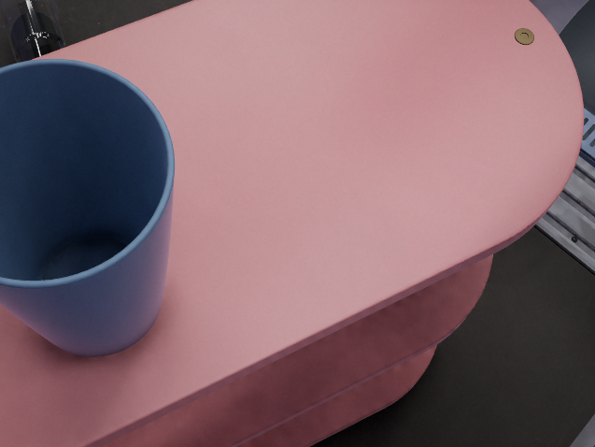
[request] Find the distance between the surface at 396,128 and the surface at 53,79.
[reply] ~182 millimetres
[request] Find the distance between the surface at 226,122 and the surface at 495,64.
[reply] ~139 millimetres
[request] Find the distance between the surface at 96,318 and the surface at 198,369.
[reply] ~78 millimetres
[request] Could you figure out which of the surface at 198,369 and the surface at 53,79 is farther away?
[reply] I think the surface at 198,369.
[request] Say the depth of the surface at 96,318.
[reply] Around 297 millimetres.
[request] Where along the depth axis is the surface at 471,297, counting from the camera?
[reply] Somewhere near 566 millimetres.
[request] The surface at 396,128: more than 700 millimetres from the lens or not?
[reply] no
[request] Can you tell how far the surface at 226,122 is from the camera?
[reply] I'd estimate 414 millimetres.
